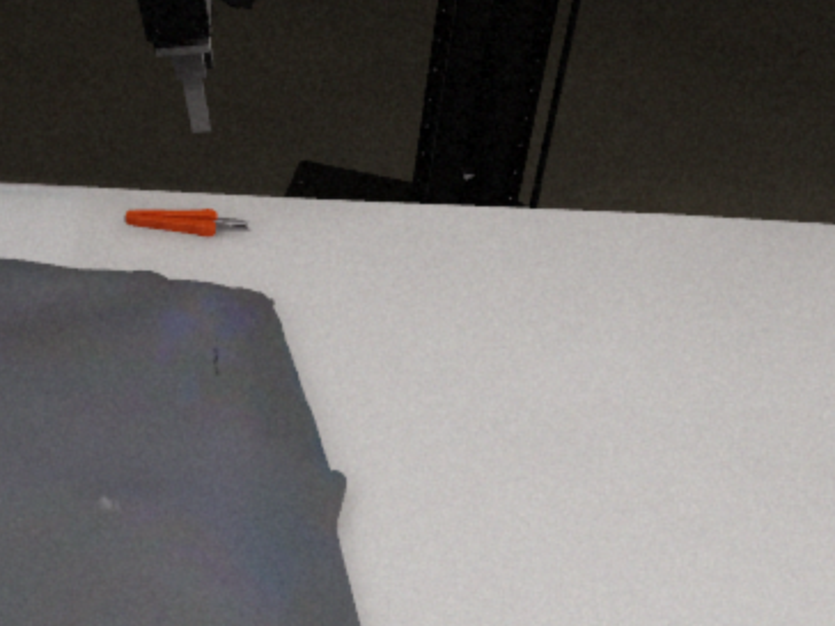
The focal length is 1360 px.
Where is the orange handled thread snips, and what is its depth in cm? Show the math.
Position in the image: (193, 225)
Endpoints: (126, 222), (250, 222)
Apparent size = 250 - 126 = 124 px
Actual size: about 10.0 cm
Depth = focal length * actual size / apparent size = 1360 * 10.0 / 124 = 109.7 cm
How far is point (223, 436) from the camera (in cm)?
85.1
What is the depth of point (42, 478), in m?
0.786
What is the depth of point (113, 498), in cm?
77.5
